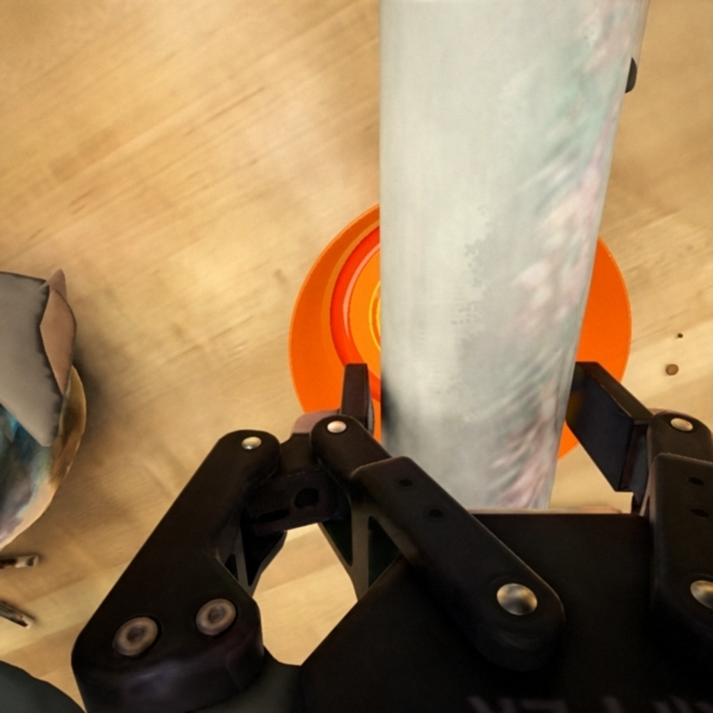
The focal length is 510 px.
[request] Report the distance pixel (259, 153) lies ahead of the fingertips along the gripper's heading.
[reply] 6.7 cm
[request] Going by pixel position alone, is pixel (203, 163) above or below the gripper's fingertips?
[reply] above
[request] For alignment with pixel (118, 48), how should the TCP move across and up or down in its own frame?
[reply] left: 12.3 cm; up: 10.2 cm
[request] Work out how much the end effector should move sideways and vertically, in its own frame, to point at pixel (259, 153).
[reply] left: 7.4 cm; up: 6.6 cm
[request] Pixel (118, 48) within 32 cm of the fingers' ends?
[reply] yes
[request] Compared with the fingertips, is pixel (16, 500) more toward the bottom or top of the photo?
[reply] bottom
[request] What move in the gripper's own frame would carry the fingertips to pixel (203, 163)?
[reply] left: 9.6 cm; up: 6.3 cm; forward: 6.7 cm
